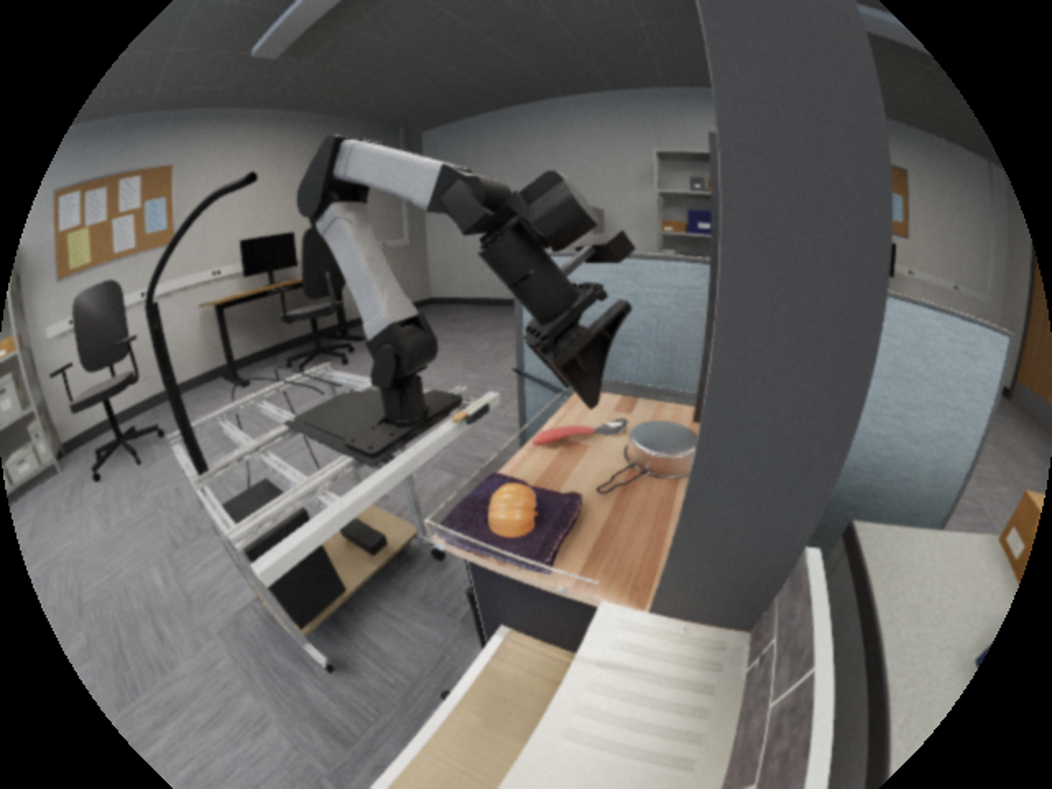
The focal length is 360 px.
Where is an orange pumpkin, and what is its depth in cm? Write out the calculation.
Position in the image: (508, 500)
Edges: (488, 510), (534, 510)
Span in pixels = 534 - 488 = 46 px
True span ~ 4.1 cm
Depth = focal length * true span / span in pixels = 360 * 4.1 / 46 = 32.1 cm
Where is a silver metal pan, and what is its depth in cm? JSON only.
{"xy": [664, 446], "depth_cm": 39.7}
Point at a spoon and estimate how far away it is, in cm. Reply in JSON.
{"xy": [554, 434], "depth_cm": 46.2}
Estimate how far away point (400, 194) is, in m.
0.36
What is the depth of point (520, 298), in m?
0.37
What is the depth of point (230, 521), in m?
0.33
